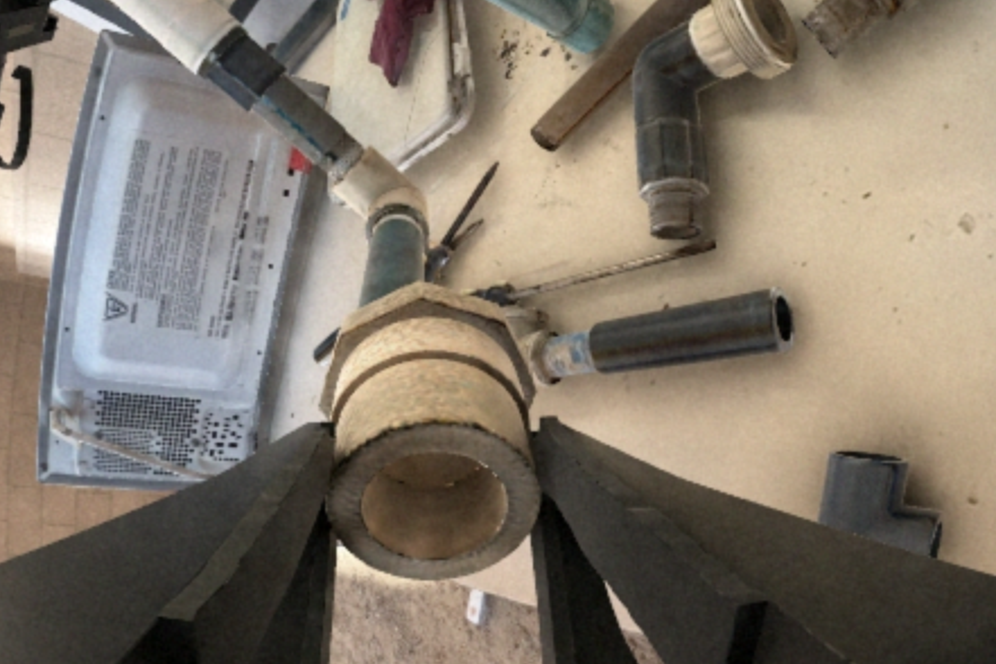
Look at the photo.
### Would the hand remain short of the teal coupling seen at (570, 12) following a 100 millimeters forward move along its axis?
yes

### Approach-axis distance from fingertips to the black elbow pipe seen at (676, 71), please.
206 millimeters

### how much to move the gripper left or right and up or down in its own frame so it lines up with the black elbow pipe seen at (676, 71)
right by 123 millimeters and up by 58 millimeters

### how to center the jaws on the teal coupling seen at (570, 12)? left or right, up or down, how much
right by 90 millimeters and up by 87 millimeters

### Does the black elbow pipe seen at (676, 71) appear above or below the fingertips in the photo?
above

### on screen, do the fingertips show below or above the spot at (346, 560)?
above

